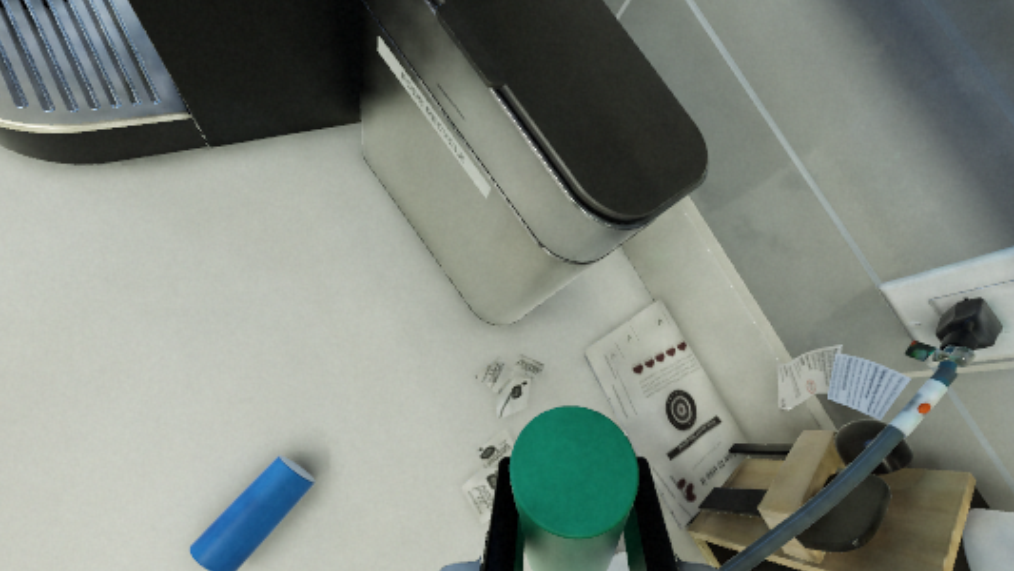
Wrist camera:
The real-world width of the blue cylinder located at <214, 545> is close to 0.031 m.
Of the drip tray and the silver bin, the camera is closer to the silver bin.
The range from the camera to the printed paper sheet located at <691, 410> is 0.428 m.
